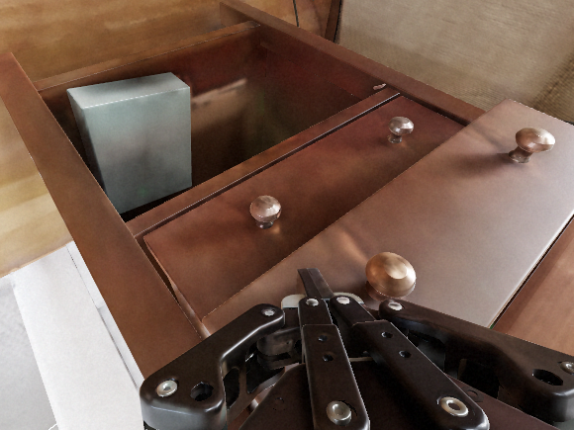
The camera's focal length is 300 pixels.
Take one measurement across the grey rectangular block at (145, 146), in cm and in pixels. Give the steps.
Real span ≈ 20.3 cm
Edge pixels: (125, 80), (161, 197)
Span in pixels = √((161 - 125)² + (197 - 80)²) = 122 px
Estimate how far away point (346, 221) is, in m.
0.204
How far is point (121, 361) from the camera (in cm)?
57.9
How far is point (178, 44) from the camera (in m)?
0.479
